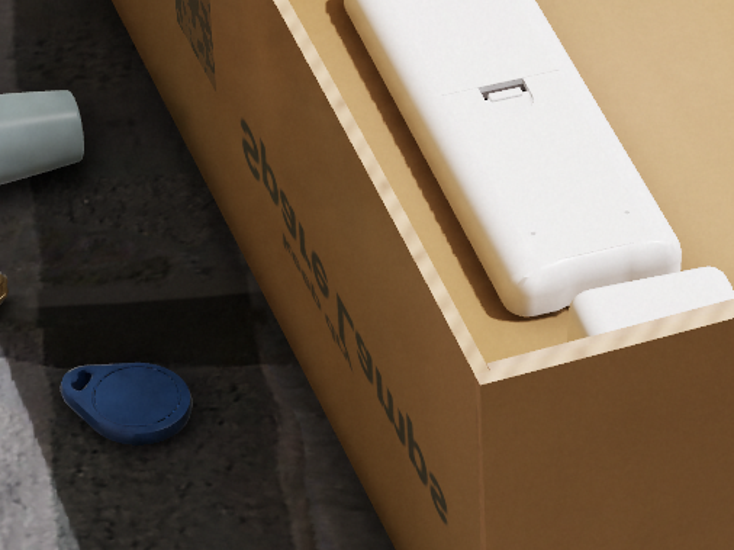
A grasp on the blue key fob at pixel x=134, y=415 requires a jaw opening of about 3.1 centimetres.
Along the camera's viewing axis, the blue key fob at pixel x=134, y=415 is 95.8 centimetres out.
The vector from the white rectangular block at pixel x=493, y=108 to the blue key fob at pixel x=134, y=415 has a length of 13.6 centimetres.
